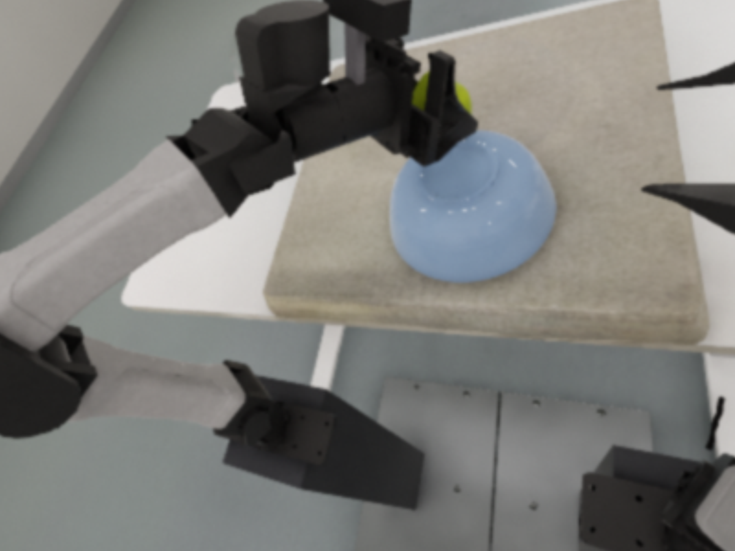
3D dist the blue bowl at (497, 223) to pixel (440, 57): 18 cm
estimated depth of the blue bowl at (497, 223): 48 cm
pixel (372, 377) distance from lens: 138 cm
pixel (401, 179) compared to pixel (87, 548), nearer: pixel (401, 179)
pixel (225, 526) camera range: 131 cm
